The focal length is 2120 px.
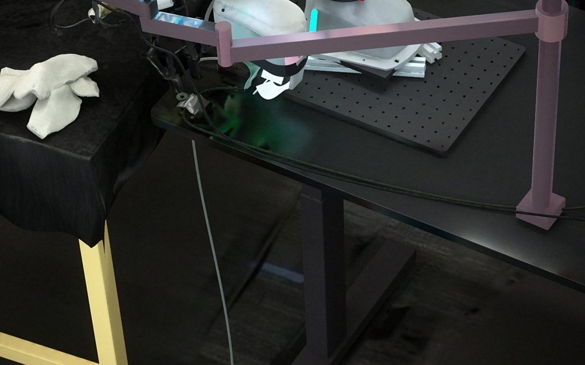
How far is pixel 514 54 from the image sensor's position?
3693 mm

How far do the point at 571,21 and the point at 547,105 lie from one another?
569 mm

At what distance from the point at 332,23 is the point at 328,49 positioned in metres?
0.508

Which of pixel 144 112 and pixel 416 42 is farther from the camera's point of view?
pixel 144 112

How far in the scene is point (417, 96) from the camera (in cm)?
362.5

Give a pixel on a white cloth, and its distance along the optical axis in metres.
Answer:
(53, 83), 3.566 metres

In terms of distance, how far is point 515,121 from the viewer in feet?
11.783

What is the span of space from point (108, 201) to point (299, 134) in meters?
0.344

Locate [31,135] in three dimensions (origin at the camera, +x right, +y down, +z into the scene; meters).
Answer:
(-0.440, -0.080, 3.572)

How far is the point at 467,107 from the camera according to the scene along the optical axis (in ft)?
11.810

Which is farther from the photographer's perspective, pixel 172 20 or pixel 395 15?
pixel 395 15

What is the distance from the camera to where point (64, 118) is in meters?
3.576

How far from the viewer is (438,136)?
3.551 m

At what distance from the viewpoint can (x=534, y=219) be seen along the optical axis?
339.5 centimetres

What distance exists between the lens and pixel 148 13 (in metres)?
3.115

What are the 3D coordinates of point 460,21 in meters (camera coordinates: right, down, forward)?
(0.247, -0.238, 3.123)

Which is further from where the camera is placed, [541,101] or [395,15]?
[395,15]

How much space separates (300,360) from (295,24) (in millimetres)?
1027
